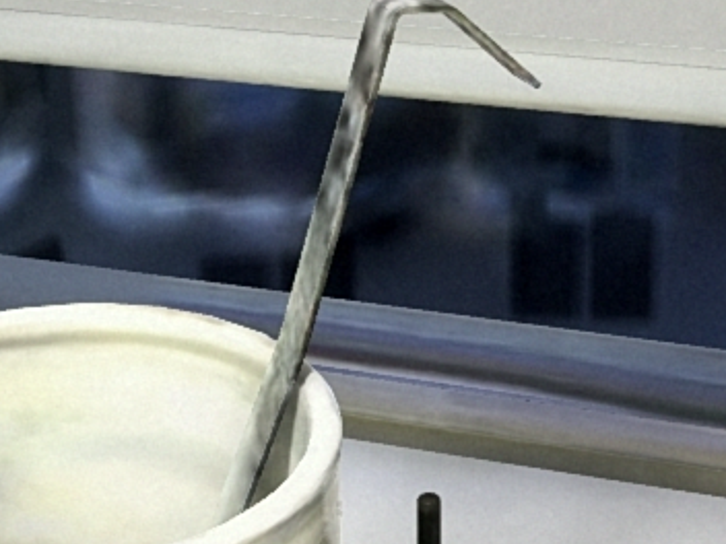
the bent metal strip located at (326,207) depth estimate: 458 millimeters
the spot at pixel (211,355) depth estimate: 498 millimeters
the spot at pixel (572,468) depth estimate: 1185 millimeters
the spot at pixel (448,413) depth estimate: 1222 millimeters
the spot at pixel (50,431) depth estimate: 516 millimeters
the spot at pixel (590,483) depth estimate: 1176 millimeters
